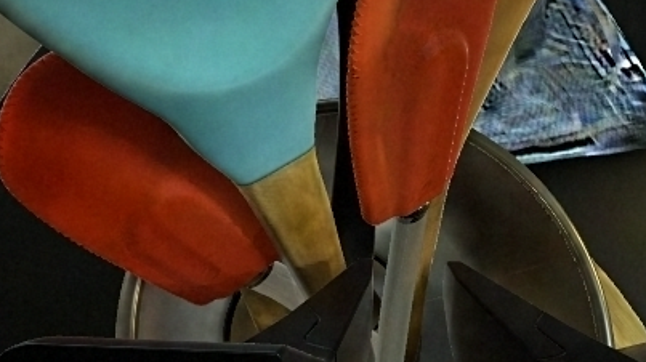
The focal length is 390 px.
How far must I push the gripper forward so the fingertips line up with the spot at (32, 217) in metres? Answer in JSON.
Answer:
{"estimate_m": 0.120}
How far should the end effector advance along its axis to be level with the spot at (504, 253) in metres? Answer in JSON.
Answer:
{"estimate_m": 0.057}
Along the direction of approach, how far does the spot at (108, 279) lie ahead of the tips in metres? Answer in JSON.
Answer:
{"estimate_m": 0.107}
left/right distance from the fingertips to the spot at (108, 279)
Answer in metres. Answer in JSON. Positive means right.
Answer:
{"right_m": -0.174}
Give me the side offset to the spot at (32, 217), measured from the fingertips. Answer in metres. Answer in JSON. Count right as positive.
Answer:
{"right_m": -0.223}
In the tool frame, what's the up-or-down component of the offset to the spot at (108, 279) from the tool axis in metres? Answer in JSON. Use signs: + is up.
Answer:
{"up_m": -0.066}
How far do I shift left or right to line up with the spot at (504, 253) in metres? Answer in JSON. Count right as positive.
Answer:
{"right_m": 0.045}
